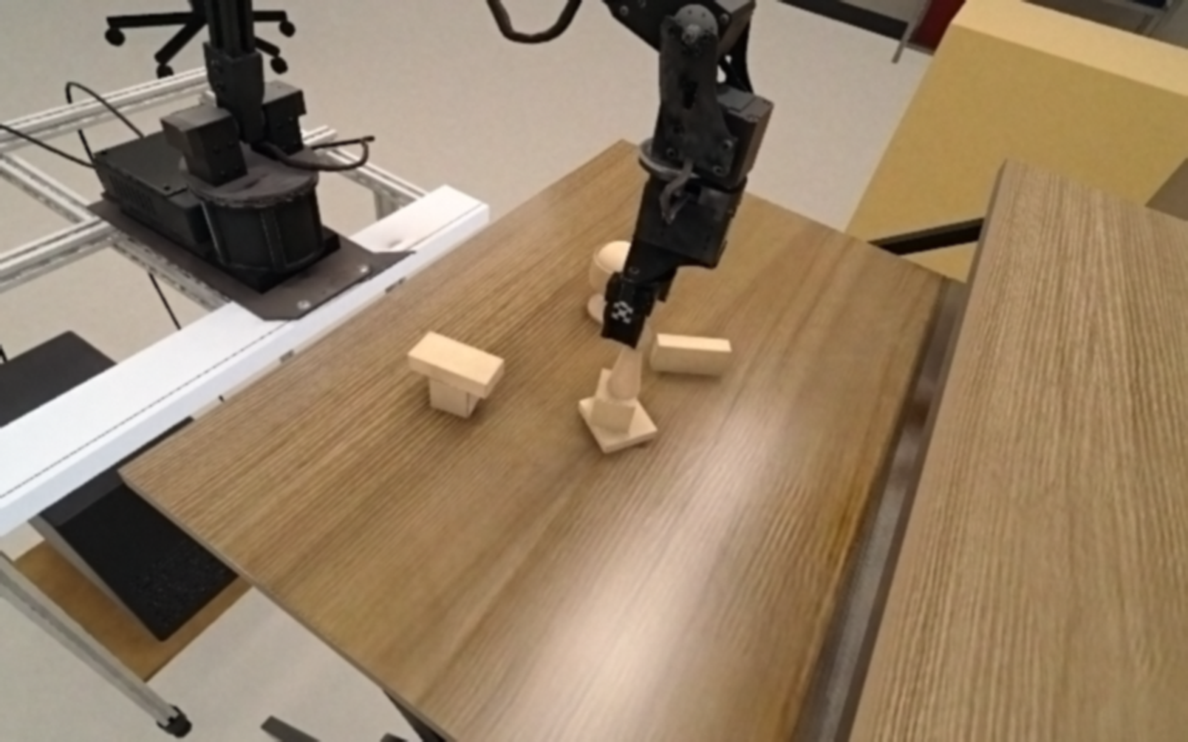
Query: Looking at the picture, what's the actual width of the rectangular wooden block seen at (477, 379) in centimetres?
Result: 3.2 cm.
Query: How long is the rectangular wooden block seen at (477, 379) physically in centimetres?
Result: 6.2 cm.
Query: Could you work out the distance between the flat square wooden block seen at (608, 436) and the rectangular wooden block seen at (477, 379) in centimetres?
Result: 10.2 cm.
